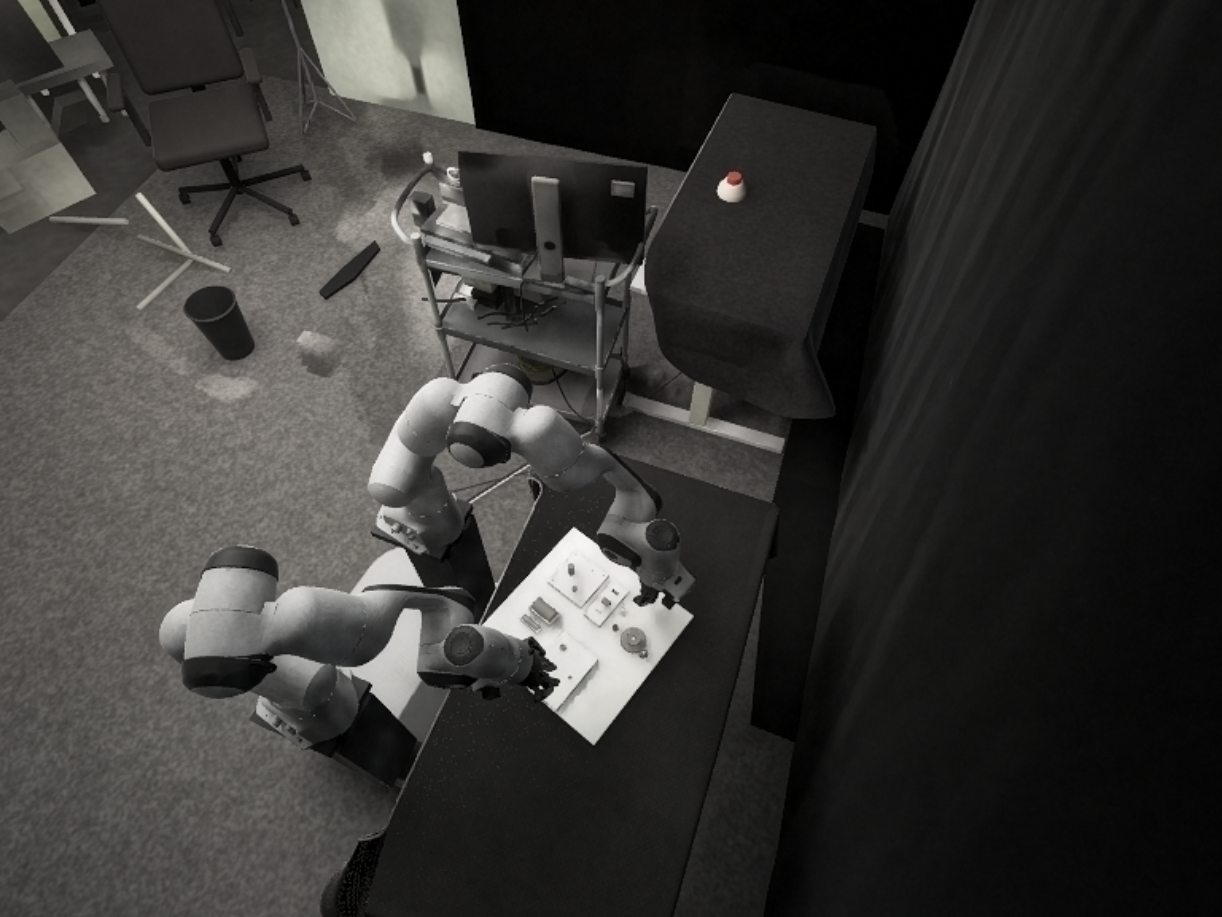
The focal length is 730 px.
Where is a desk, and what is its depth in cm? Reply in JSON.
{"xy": [734, 335], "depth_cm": 238.5}
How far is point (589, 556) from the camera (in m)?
1.862
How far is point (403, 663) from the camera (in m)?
2.213
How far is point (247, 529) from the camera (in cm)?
277.0
